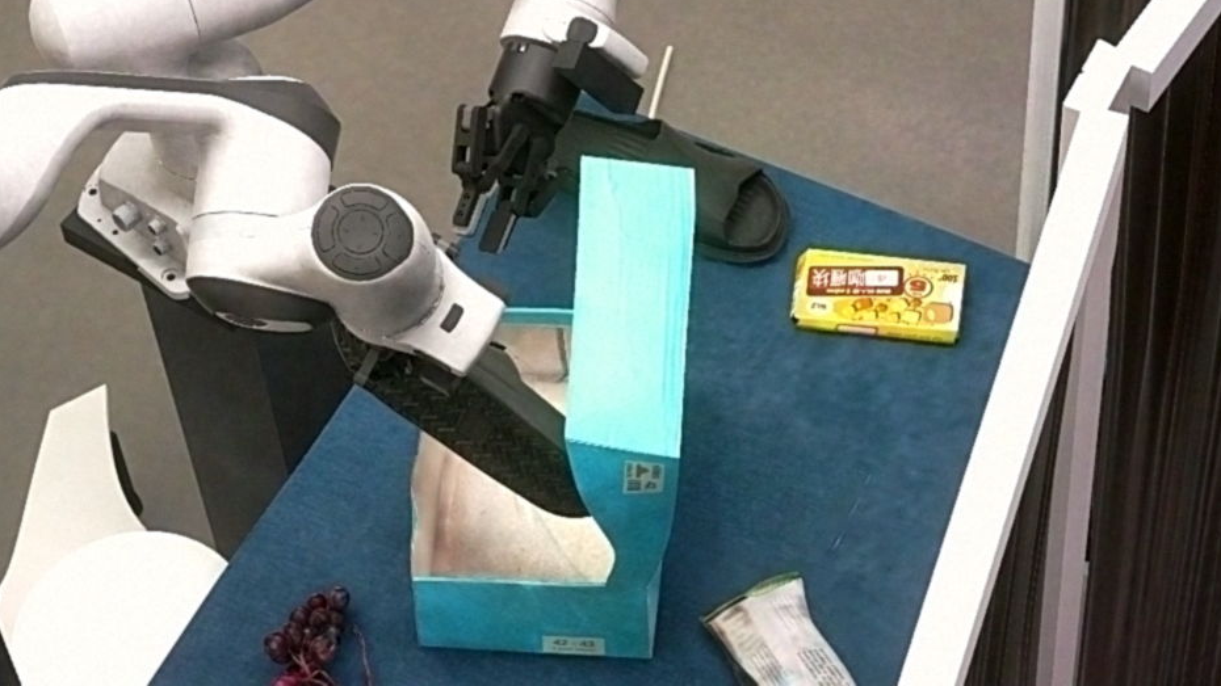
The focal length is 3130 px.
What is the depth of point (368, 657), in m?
2.632
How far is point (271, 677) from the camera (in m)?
2.627
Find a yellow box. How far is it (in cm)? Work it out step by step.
Pixel: (898, 311)
Edge pixels: (794, 287), (962, 304)
Span in pixels = sqrt((962 - 794)^2 + (304 - 287)^2) = 169 px
Real span ≈ 15.2 cm
Distance = focal length * real span / span in pixels = 3130 * 15.2 / 169 = 281.5 cm
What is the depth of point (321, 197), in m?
2.271
